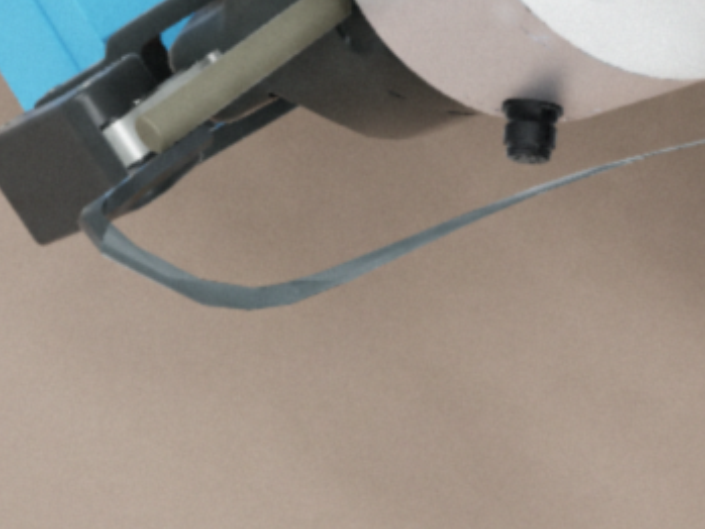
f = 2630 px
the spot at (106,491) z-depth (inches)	29.4
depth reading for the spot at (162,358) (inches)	30.5
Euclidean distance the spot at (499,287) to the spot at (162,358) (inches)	4.1
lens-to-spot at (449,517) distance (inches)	29.3
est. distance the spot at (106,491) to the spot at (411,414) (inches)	3.6
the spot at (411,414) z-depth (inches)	30.2
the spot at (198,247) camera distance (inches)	31.6
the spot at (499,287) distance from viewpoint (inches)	31.4
